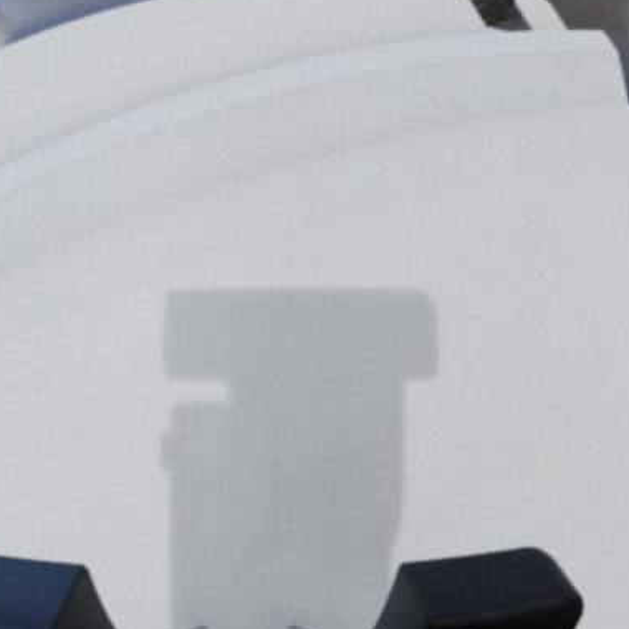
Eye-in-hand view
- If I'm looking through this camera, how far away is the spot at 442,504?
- 16.8 centimetres
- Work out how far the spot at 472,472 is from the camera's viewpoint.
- 17.1 centimetres
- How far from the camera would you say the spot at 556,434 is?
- 17.7 centimetres
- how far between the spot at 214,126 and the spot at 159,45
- 6.5 centimetres
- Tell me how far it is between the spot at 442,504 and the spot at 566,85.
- 20.3 centimetres
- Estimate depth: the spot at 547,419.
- 17.8 centimetres
